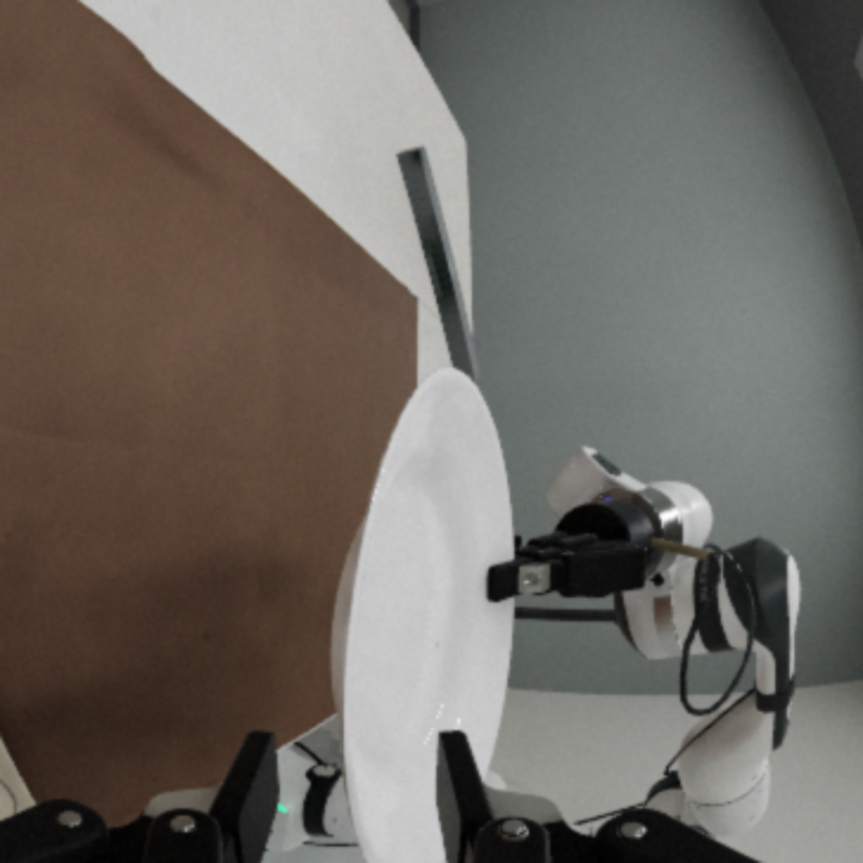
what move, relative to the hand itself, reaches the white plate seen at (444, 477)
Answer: 38 mm to the right / 67 mm up / 145 mm forward
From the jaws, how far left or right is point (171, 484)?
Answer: 198 mm to the left
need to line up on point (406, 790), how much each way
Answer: 18 mm to the right / 71 mm down
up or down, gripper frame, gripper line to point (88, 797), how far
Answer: 249 mm down
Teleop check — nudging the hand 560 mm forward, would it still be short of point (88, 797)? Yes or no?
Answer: no
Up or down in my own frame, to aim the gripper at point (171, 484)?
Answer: up
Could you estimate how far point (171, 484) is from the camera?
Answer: 495 mm
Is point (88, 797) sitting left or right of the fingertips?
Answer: left
